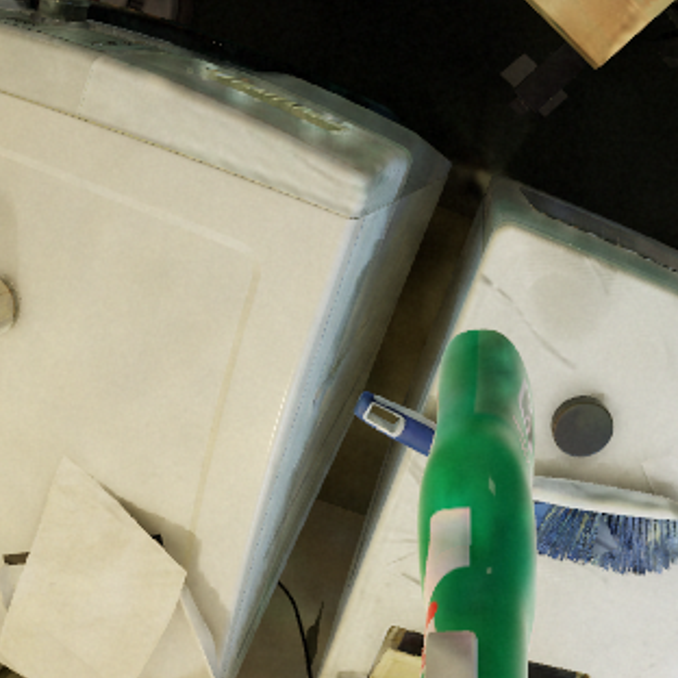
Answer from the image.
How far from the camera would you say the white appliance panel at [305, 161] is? Approximately 0.378 meters
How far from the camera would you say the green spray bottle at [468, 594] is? Approximately 0.189 meters
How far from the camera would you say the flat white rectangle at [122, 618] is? Approximately 0.522 meters
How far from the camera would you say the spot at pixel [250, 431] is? Approximately 0.442 meters
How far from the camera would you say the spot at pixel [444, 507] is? Approximately 0.208 meters
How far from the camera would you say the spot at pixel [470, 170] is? Approximately 1.325 meters
